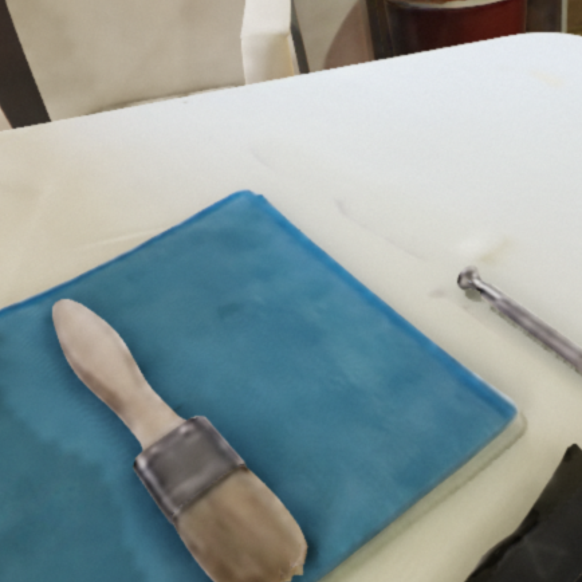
depth margin the point at (122, 271) over the point at (109, 545):
10.2 cm.
front-most of the wooden paintbrush at pixel (235, 503), the point at (213, 232):
The wooden paintbrush at pixel (235, 503).
the point at (216, 500) distance from lens:
19.6 cm.
